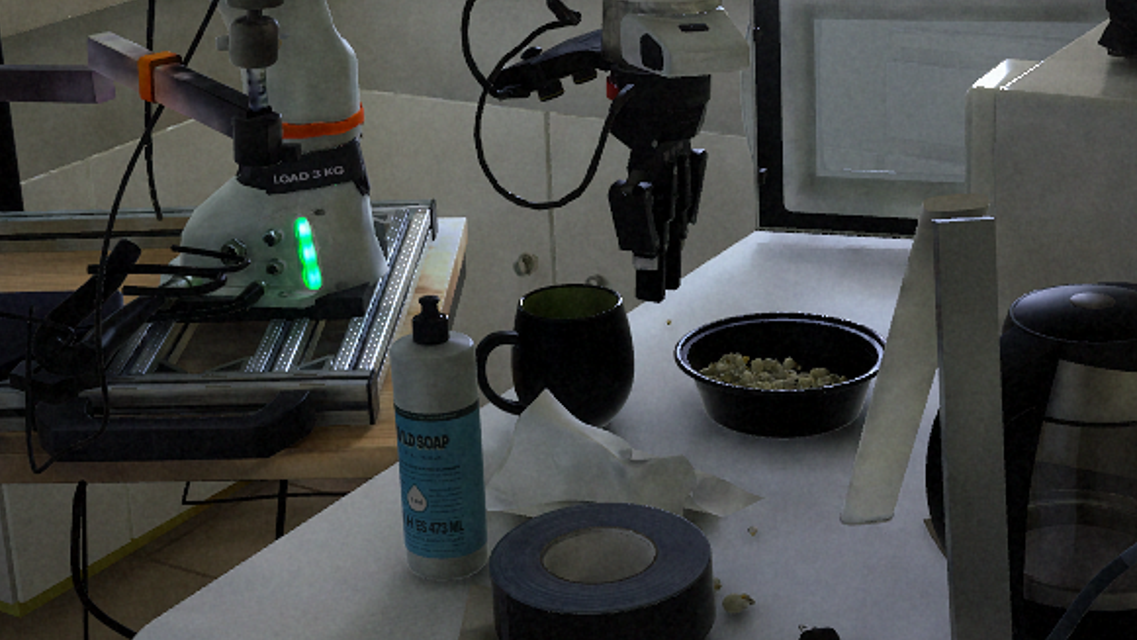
**Question:** Is the soap bottle at x=437, y=527 small enough across to fit a 0.1 m opening?
A) Yes
B) No
**Answer:** A) Yes

**Question:** For the soap bottle at x=437, y=527 and the black cable at x=194, y=290, which is farther from the camera?
A) the black cable
B) the soap bottle
**Answer:** A) the black cable

**Question:** What's the as-the-crow-flies distance from the soap bottle at x=437, y=527 to the black cable at x=194, y=290?
A) 0.4 m
B) 0.1 m
C) 0.6 m
D) 0.2 m
**Answer:** A) 0.4 m

**Question:** Need the soap bottle at x=437, y=527's length.
A) 0.1 m
B) 0.2 m
**Answer:** B) 0.2 m

